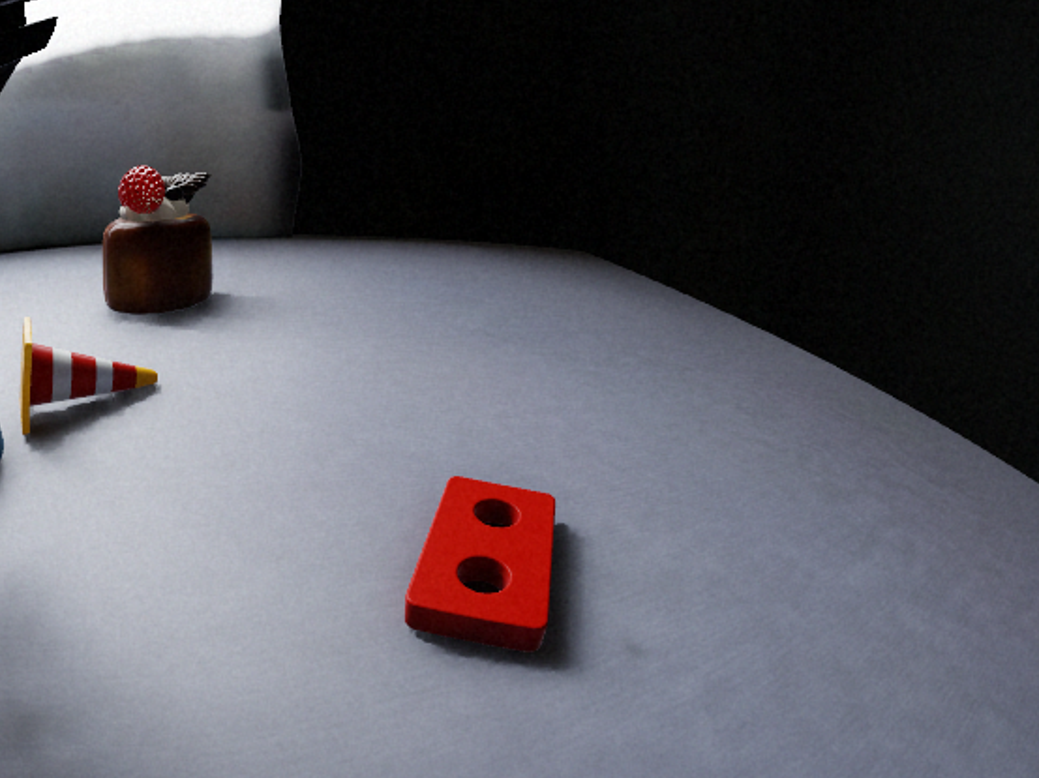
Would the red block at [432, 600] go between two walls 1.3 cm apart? no
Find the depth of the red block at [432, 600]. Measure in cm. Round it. 9
